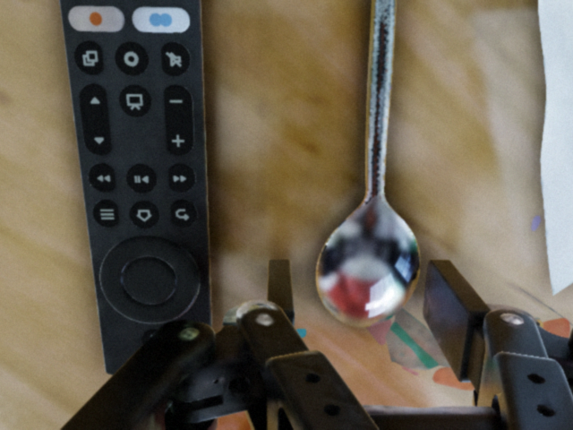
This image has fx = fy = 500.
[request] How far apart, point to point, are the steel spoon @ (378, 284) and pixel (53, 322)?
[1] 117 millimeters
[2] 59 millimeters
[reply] [1]
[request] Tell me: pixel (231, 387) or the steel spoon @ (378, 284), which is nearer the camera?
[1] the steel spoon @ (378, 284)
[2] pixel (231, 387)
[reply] [2]
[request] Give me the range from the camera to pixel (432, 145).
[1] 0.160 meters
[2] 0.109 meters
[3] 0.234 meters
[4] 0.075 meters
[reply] [1]
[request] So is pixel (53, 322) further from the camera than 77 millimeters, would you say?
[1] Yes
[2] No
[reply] [1]
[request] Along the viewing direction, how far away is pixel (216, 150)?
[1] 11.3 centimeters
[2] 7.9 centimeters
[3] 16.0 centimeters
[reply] [3]
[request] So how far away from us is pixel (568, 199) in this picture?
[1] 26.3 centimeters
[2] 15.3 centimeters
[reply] [2]
